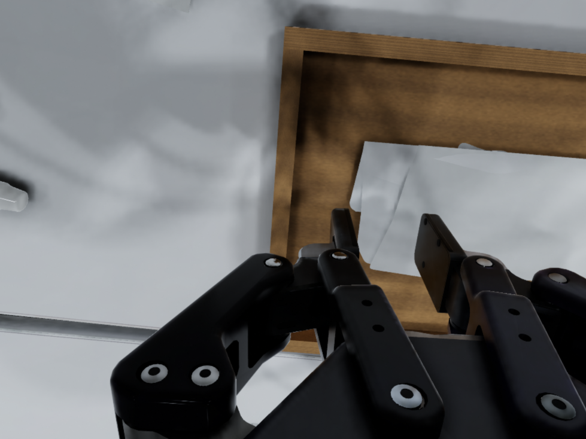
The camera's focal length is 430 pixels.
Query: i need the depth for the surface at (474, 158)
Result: 19.7cm
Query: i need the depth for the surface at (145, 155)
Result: 21.5cm
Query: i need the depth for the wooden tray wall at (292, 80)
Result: 17.4cm
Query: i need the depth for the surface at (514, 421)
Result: 7.4cm
